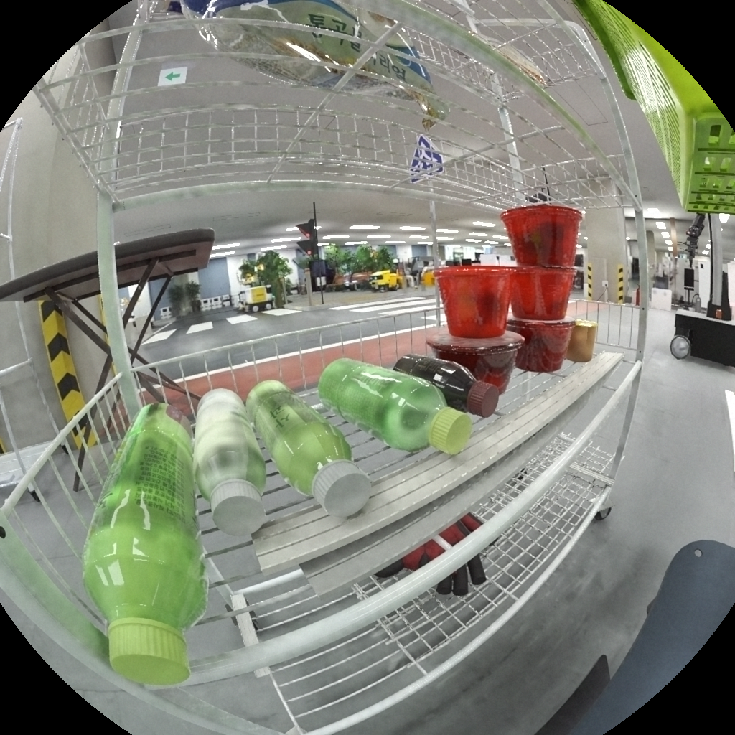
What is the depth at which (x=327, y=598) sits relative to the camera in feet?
1.39

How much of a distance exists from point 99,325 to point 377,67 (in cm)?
149.5

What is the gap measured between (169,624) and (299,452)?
12.3 centimetres

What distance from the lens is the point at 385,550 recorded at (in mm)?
144

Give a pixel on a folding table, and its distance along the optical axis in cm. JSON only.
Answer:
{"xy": [168, 250], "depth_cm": 67.4}

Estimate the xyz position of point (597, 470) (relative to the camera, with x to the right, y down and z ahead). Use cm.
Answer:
(50.0, 22.4, 49.3)

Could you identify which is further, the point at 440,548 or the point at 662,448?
the point at 662,448

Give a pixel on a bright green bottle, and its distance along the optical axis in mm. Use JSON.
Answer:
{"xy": [129, 564], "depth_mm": 70}

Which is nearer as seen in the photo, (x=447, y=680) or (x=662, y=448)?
(x=447, y=680)

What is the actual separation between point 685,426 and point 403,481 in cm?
127.1

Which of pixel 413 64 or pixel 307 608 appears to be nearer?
pixel 413 64

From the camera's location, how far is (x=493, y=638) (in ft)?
1.00

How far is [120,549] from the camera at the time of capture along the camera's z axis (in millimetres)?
72

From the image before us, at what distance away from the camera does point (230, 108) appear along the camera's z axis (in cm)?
22.3

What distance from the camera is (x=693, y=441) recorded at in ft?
1.87

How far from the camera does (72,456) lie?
0.339 ft

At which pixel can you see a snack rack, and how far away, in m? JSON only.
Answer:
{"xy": [497, 523], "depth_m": 0.149}

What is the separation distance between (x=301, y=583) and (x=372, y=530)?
1.506ft

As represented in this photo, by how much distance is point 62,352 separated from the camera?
0.82 meters

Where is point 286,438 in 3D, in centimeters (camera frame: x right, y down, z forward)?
(-5.2, 4.6, 18.7)
